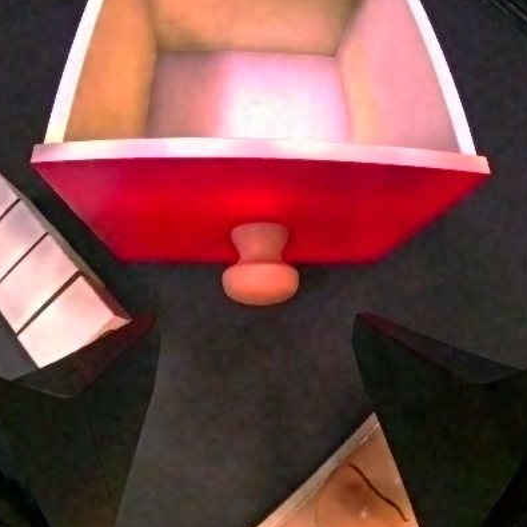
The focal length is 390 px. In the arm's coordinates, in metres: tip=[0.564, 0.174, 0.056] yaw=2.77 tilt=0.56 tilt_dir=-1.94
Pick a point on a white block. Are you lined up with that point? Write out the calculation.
White block: pixel (59, 263)
Where the gripper would land: (245, 340)
Error right in the picture: about -0.075 m
Error up in the picture: about 0.025 m
Picture right, in the arm's axes = (cos(yaw), sin(yaw)) = (cos(2.77), sin(2.77)) = (-0.932, 0.363)
Picture up, in the arm's axes = (-sin(yaw), cos(yaw)) = (-0.363, -0.932)
Move = error right * picture right + error up * picture up = -0.075 * (-0.932, 0.363) + 0.025 * (-0.363, -0.932) = (0.061, -0.051) m
Target = tip + move = (0.564, 0.174) + (0.061, -0.051) = (0.625, 0.123) m
Distance to move = sqrt(0.061^2 + (-0.051)^2) = 0.080 m
Lined up (within 0.02 m)? 0.080 >= 0.02, so no
